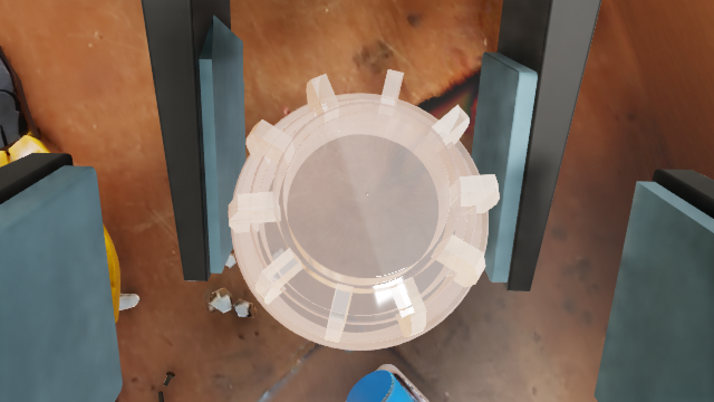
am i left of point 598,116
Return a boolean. True
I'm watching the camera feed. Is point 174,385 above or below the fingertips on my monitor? Below.
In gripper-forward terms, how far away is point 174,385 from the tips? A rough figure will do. 5 inches.
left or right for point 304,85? Left.
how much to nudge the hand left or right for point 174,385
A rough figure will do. Left by 3 inches.
